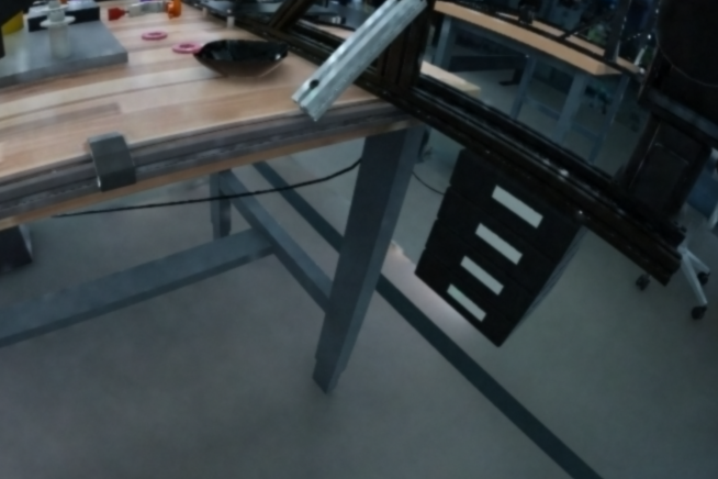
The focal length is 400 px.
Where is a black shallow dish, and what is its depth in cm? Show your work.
Position in the image: (225, 57)
Endpoints: (195, 58), (285, 58)
Span in pixels = 285 − 195 = 90 px
Real span ≈ 8.7 cm
Distance = focal length × real span / span in pixels = 400 × 8.7 / 90 = 38.7 cm
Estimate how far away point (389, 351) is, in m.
1.06
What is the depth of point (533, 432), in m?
0.83
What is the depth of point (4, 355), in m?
0.81
